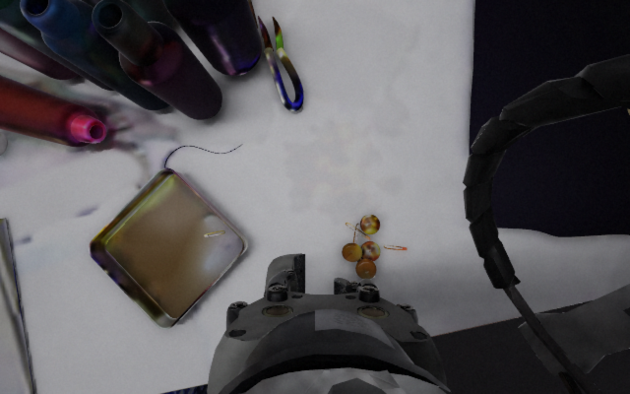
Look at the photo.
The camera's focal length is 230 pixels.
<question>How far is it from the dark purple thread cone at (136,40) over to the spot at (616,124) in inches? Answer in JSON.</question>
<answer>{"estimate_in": 15.3}</answer>
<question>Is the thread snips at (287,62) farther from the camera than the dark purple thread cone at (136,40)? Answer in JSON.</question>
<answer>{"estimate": true}</answer>
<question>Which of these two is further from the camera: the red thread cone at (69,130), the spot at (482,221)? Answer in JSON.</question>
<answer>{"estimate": "red thread cone at (69,130)"}</answer>
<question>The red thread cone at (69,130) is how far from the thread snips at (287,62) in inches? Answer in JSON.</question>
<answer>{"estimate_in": 8.4}</answer>
